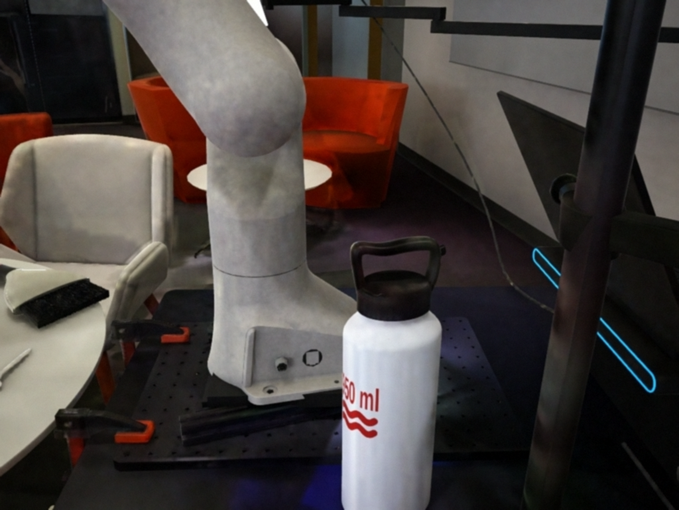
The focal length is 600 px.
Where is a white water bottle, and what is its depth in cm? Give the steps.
Position in the image: (391, 361)
Edges: (342, 409), (436, 410)
Span in the image = √((436 - 342)² + (410 - 409)²) = 94 px
True span ≈ 8.7 cm
Distance from the camera = focal length × true span / span in the image = 600 × 8.7 / 94 = 55.5 cm
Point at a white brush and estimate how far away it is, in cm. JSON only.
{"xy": [75, 292], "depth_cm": 108.9}
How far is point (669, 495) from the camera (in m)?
0.616
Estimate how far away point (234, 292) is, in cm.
66.9
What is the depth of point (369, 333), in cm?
51.5
